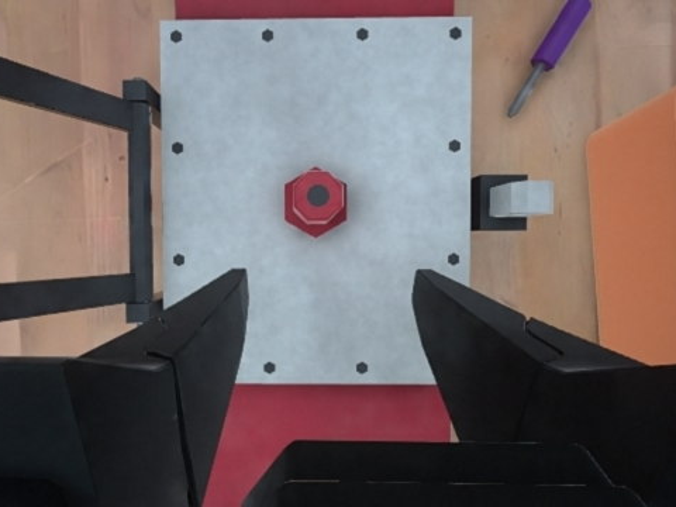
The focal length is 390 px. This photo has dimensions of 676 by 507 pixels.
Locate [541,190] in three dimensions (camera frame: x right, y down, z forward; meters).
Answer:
(0.074, -0.023, 0.153)

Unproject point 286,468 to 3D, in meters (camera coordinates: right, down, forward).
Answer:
(-0.003, 0.012, 0.021)

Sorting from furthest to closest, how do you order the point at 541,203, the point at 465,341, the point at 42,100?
the point at 541,203
the point at 42,100
the point at 465,341

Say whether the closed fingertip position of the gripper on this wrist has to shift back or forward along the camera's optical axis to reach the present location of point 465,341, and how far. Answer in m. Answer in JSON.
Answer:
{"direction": "back", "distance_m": 0.029}

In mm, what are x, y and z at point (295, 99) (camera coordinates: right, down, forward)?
(-19, -65, 164)

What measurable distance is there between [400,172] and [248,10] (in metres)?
0.099

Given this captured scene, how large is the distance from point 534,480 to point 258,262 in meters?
0.150

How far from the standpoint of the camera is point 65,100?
0.126 metres

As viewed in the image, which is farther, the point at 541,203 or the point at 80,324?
the point at 80,324

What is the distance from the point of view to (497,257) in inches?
10.33

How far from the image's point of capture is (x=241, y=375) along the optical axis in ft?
0.541

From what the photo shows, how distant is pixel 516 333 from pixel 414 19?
14.9 centimetres

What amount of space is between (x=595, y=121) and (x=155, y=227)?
11.37 inches

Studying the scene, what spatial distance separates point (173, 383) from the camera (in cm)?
5.8

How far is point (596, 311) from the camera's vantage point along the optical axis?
0.270 m

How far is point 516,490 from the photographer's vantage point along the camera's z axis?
0.78 inches

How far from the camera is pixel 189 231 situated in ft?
0.528

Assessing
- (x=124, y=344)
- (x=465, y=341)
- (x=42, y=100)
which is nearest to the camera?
(x=124, y=344)

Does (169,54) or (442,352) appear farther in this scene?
(169,54)

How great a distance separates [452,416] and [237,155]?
0.416ft

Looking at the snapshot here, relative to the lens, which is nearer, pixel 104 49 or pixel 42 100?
pixel 42 100

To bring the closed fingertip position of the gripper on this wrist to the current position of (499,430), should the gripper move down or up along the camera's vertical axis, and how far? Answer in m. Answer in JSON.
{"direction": "down", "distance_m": 0.022}

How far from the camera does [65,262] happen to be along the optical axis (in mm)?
235

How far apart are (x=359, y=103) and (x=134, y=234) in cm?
10.9

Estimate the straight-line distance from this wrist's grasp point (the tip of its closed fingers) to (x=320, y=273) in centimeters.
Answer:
5.7

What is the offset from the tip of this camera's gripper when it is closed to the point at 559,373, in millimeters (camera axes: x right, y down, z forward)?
(34, 8, -52)

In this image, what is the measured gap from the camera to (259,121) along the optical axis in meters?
0.163
